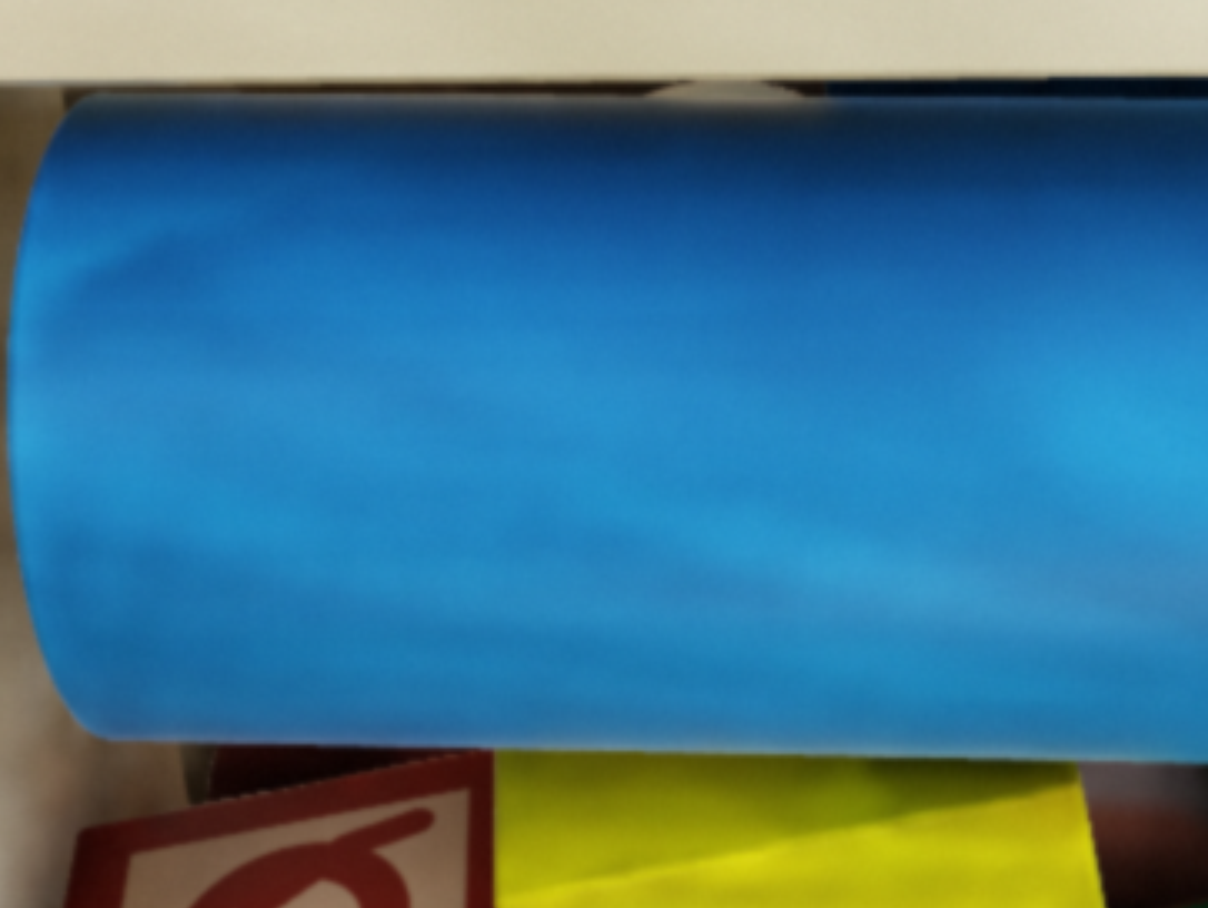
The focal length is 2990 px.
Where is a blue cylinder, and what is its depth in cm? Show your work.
Location: (962, 328)
Opposite edges: (727, 754), (733, 97)
Size in pixels = sqrt((733 - 727)^2 + (754 - 97)^2) = 657 px
Actual size: about 2.8 cm
Depth = focal length * actual size / size in pixels = 2990 * 2.8 / 657 = 12.7 cm
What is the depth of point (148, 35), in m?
0.111
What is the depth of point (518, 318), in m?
0.122
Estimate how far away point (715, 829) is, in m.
0.145
